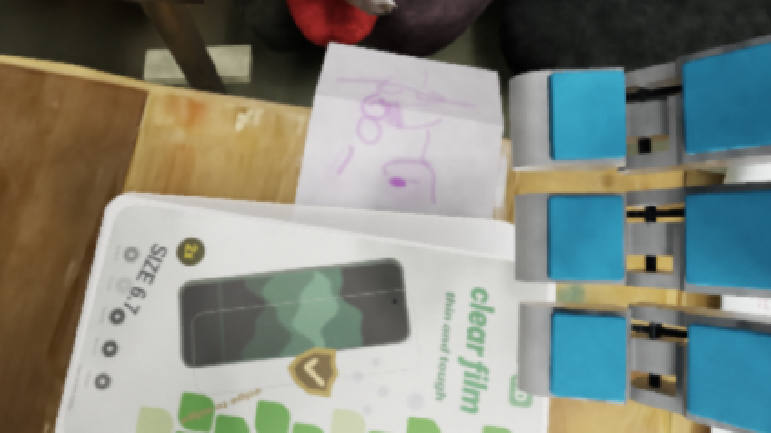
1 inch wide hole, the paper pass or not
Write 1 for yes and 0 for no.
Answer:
0
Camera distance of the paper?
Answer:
approx. 8.0 inches
